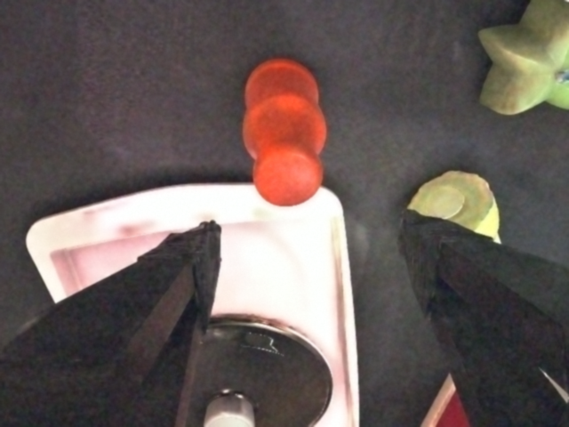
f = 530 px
By how much, and which way, is the red ketchup bottle off to the side of the gripper? [cm] Number only. Use signs: + is right.
=> -0.6
How far to the side of the end effector does the surface at (328,387) lie? [cm] Number only. Use signs: + is right.
=> 2.2
how much distance between gripper fingers and the surface at (160,154)
[cm] Number only.
=> 10.9
How far in front of the end effector tip, along its axis, is the red ketchup bottle? [cm] Number only.
=> 4.5
